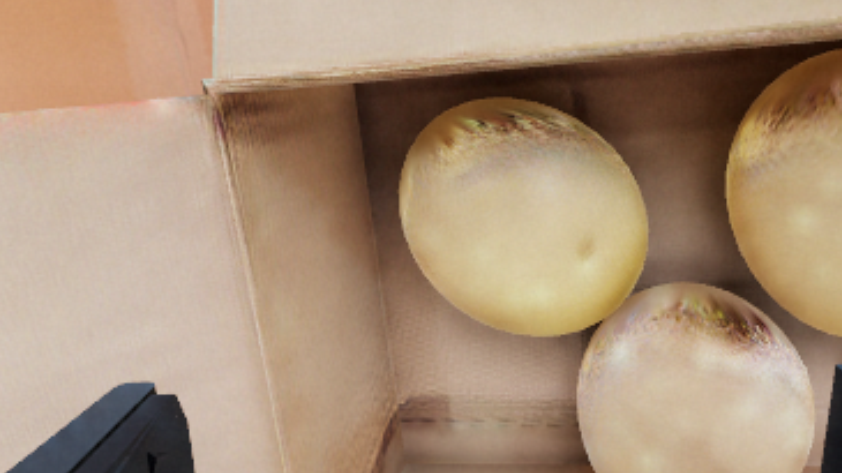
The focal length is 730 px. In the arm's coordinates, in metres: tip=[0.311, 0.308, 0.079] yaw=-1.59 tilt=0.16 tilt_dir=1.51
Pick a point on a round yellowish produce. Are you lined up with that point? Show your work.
Round yellowish produce: at (711, 462)
Going straight down, the gripper lands at: (563, 244)
Error right in the picture ≈ 0.031 m
Error up in the picture ≈ -0.042 m
Picture right, in the arm's axes = (cos(yaw), sin(yaw)) = (cos(-1.59), sin(-1.59)) = (-0.019, -1.000)
Picture up, in the arm's axes = (-sin(yaw), cos(yaw)) = (1.000, -0.019)
Move = error right × picture right + error up × picture up = 0.031 × (-0.019, -1.000) + (-0.042) × (1.000, -0.019) = (-0.043, -0.030) m
Goal = tip + move = (0.311, 0.308) + (-0.043, -0.030) = (0.268, 0.278) m
Distance to move = √((-0.043)² + (-0.030)²) = 0.052 m
Lined up (within 0.02 m)? 0.052 ≥ 0.02, so no
